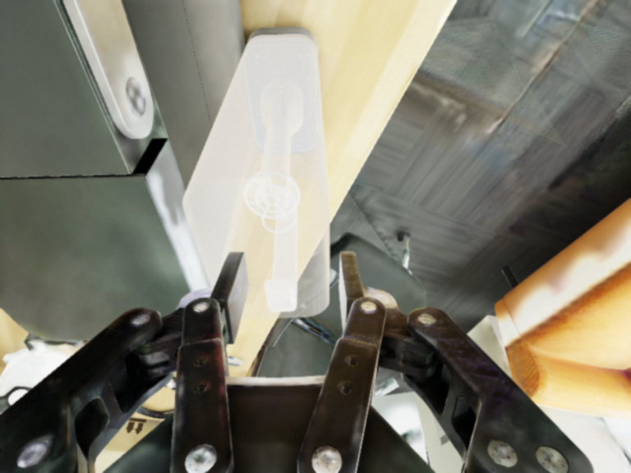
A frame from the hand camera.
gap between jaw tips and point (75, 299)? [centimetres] 14.1 centimetres.
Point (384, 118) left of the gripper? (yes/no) No.
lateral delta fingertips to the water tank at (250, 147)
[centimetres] 2.6 centimetres to the left.
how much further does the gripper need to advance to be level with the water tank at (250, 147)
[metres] 0.054 metres.
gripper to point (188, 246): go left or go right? Left.
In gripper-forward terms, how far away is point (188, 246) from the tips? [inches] 1.4 inches.
